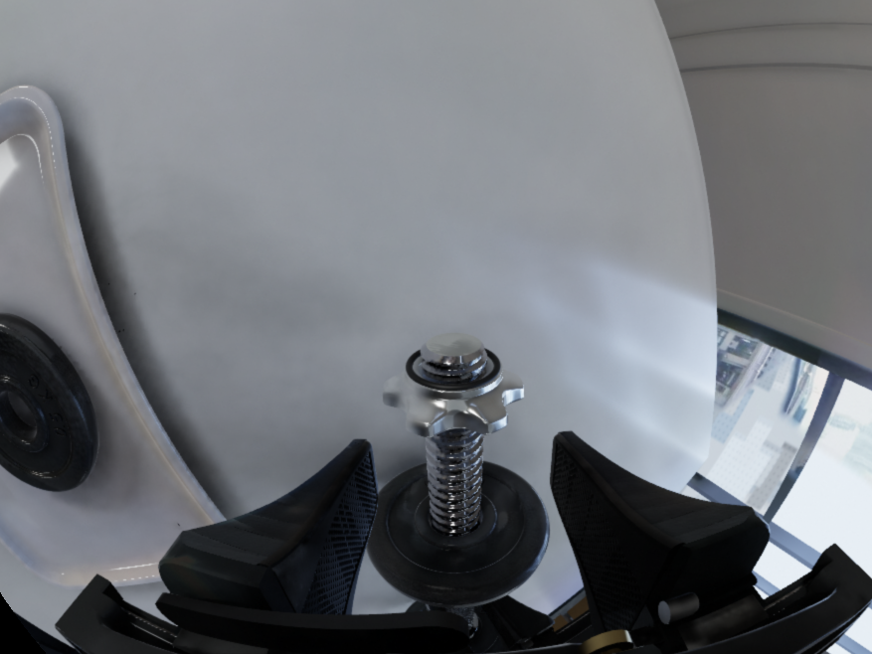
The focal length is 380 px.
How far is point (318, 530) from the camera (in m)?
0.06
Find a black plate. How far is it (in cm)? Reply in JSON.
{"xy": [46, 367], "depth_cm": 8.4}
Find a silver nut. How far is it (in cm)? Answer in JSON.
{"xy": [423, 411], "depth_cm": 12.1}
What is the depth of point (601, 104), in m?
0.19
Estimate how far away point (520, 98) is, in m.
0.17
